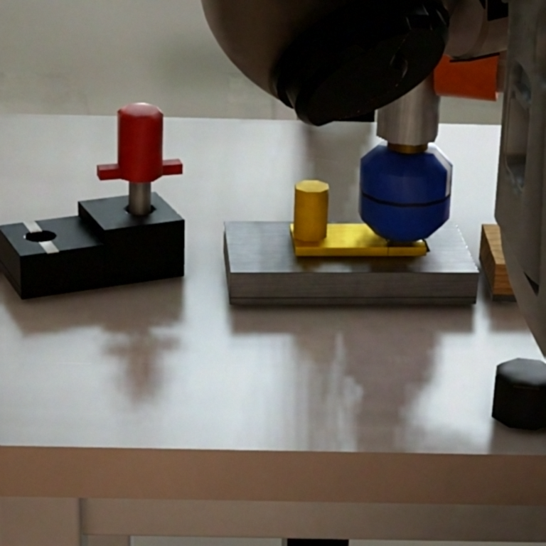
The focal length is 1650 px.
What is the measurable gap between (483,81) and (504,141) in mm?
350

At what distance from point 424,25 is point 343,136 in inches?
21.61

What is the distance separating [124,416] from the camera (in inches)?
28.50

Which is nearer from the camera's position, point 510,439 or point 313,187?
point 510,439

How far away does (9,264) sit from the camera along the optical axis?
2.770 ft

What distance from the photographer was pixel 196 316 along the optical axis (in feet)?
2.694

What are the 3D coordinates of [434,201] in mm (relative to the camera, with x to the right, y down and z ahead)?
(81, -36, 834)

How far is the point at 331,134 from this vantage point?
3.575 feet

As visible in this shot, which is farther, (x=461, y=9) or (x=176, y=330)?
(x=176, y=330)

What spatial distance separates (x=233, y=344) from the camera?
79.3 centimetres

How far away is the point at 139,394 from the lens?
74.3 centimetres

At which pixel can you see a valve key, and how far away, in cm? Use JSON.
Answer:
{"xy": [148, 146], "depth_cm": 83.8}

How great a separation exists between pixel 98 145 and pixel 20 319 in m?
0.264

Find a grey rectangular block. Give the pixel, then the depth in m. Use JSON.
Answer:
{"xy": [269, 277], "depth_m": 0.827}

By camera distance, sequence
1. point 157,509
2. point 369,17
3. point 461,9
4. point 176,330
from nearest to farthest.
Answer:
point 369,17, point 461,9, point 157,509, point 176,330

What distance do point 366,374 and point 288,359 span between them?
39mm

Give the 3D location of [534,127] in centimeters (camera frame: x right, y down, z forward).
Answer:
(6.6, -3.6, 41.3)

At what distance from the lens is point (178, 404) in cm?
73.6

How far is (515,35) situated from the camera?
1.452 feet

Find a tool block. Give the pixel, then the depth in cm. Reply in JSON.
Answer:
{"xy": [72, 259], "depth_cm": 83.5}
